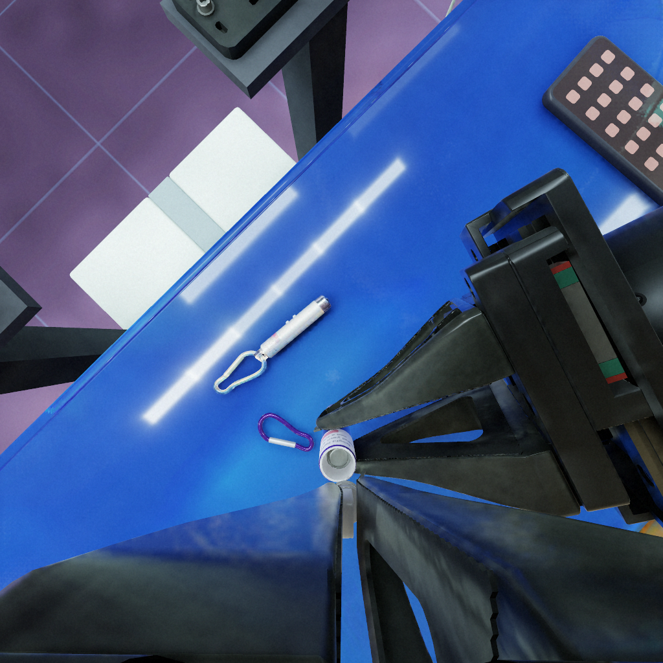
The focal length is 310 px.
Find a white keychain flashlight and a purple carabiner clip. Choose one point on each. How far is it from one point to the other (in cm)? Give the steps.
White keychain flashlight: at (318, 304), depth ≈ 23.1 cm
Purple carabiner clip: at (262, 419), depth ≈ 23.8 cm
Difference across the image ≈ 9.9 cm
Depth difference = 23.8 - 23.1 = 0.7 cm
Straight-line distance = √(difference across the image² + depth difference²) = √(9.9² + 0.7²) = 9.9 cm
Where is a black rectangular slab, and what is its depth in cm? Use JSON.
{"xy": [587, 98], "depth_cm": 23.8}
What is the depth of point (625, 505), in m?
0.090
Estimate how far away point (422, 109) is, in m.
0.247
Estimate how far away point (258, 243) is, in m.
0.245
